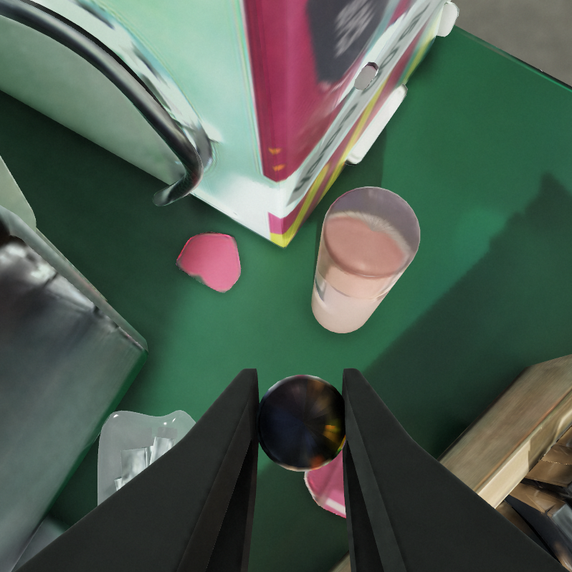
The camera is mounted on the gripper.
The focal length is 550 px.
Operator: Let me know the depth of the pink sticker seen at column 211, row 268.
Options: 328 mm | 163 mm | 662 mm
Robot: 328 mm
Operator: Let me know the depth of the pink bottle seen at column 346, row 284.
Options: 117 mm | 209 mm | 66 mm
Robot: 209 mm
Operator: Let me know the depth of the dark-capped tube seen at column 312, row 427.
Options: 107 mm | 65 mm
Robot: 107 mm
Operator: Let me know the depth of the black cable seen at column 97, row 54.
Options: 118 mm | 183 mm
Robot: 183 mm
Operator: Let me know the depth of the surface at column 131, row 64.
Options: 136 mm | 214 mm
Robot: 214 mm
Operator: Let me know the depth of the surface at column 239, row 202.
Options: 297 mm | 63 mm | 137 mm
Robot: 297 mm
